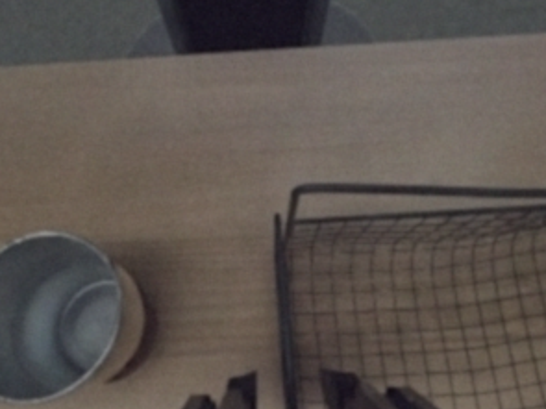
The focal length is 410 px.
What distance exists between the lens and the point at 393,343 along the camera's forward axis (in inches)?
9.83

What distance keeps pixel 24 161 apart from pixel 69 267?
4.64 inches

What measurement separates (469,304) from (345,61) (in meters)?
0.198

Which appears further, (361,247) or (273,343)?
(361,247)

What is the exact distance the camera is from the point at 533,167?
0.297m

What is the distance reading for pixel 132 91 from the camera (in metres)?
0.317

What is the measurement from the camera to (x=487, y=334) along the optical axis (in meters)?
0.253

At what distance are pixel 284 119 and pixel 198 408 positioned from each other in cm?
22.5

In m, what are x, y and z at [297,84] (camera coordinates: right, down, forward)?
(0.016, -0.090, 0.321)

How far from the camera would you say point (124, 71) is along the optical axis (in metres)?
0.324

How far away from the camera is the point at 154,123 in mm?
306

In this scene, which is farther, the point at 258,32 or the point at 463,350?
the point at 258,32

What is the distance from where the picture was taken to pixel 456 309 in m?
0.258

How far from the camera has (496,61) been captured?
0.331 meters

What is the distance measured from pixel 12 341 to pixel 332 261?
193 mm

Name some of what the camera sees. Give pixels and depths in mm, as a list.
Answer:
- silver metal cup (43, 347): 224 mm

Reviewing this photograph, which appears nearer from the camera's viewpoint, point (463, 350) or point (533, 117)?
point (463, 350)

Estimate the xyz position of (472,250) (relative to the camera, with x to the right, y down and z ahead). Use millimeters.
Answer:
(124, 31, 265)
